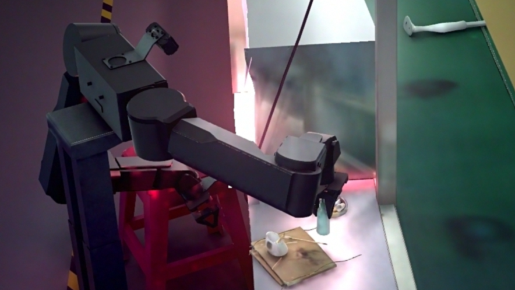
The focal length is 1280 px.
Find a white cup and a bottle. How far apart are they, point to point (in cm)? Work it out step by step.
White cup: at (274, 245), depth ≈ 278.5 cm
Bottle: at (321, 226), depth ≈ 278.8 cm
Difference in the image plane ≈ 11.1 cm
Depth difference = 278.8 - 278.5 = 0.3 cm
Total distance = √(difference in the image plane² + depth difference²) = √(11.1² + 0.3²) = 11.1 cm
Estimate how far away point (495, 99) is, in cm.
337.9
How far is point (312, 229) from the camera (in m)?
2.90
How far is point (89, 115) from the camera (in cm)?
277.0
